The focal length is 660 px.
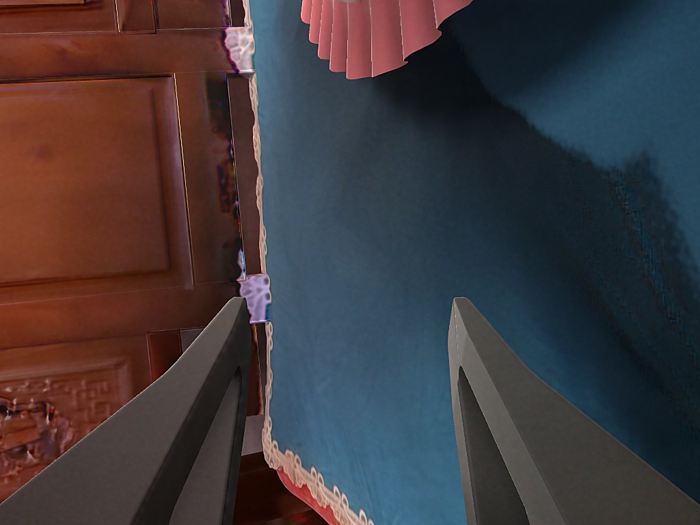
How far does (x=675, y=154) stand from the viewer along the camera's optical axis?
0.220 m

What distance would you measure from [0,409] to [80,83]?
31.7 centimetres

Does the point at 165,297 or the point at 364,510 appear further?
the point at 165,297

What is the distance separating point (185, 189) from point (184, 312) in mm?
121

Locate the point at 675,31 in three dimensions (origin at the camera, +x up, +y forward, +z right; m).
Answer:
(0.075, 0.216, 0.106)

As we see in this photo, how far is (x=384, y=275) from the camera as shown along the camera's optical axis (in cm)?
42.9

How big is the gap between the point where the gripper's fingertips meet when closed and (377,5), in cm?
17.3

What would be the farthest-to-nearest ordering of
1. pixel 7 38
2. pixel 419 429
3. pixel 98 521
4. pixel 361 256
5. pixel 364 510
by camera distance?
pixel 7 38
pixel 364 510
pixel 361 256
pixel 419 429
pixel 98 521

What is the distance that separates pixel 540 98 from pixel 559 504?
22.7 centimetres

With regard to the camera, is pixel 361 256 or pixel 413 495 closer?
pixel 413 495

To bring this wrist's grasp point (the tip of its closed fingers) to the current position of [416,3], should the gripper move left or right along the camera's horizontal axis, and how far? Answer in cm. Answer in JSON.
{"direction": "right", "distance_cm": 2.4}

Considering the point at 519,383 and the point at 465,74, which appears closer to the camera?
the point at 519,383

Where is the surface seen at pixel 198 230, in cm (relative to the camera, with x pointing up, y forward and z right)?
(3.2, 65.1, -14.8)

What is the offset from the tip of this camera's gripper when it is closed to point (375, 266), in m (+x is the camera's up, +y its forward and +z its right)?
(0.010, 0.292, 0.017)

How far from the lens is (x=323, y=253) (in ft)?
1.717

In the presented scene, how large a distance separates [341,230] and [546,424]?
39.4 centimetres

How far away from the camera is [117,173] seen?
635mm

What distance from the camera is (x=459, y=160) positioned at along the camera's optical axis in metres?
0.337

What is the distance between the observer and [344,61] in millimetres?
334

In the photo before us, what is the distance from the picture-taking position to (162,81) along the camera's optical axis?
0.640 meters

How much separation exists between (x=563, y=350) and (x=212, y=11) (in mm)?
511

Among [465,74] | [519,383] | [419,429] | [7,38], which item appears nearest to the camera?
[519,383]

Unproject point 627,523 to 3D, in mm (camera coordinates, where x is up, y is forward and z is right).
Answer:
(-30, 77, 32)

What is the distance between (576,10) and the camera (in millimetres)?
255

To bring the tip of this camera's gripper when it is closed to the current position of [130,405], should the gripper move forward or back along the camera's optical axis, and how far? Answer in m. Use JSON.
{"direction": "back", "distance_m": 0.047}

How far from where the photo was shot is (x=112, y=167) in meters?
0.633

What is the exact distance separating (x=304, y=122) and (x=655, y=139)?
34.7 centimetres
